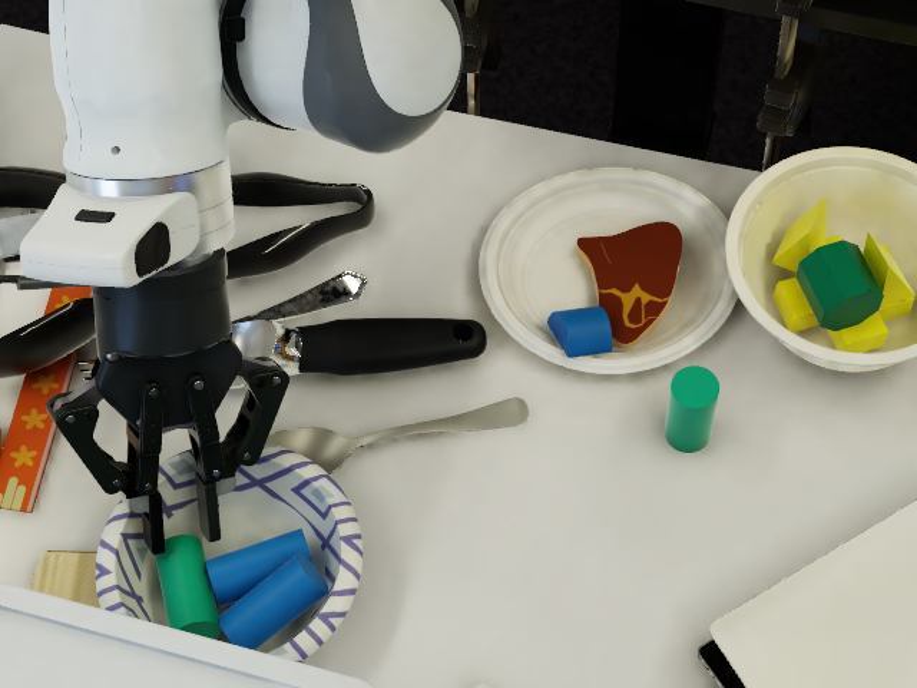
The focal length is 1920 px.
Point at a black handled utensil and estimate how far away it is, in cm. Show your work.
Position in the image: (400, 337)
Edges: (359, 318), (359, 375)
Size in pixels = 375 - 318 = 57 px
Physical size ~ 3.5 cm
Depth = focal length * physical size / size in pixels = 1920 * 3.5 / 57 = 117.9 cm
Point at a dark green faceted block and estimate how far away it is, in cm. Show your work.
Position in the image: (838, 300)
Edges: (819, 246), (858, 323)
Size in pixels = sqrt((858 - 819)**2 + (323 - 246)**2) = 86 px
Physical size ~ 5.5 cm
Depth = focal length * physical size / size in pixels = 1920 * 5.5 / 86 = 122.8 cm
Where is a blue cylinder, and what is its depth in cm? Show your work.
Position in the image: (294, 592)
Edges: (229, 639), (317, 569)
Size in pixels = sqrt((317 - 229)**2 + (639 - 569)**2) = 112 px
Physical size ~ 6.3 cm
Depth = focal length * physical size / size in pixels = 1920 * 6.3 / 112 = 108.0 cm
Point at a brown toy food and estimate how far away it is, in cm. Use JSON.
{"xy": [636, 308], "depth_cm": 119.2}
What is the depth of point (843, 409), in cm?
117.2
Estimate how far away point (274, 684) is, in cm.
97.0
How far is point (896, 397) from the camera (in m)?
1.18
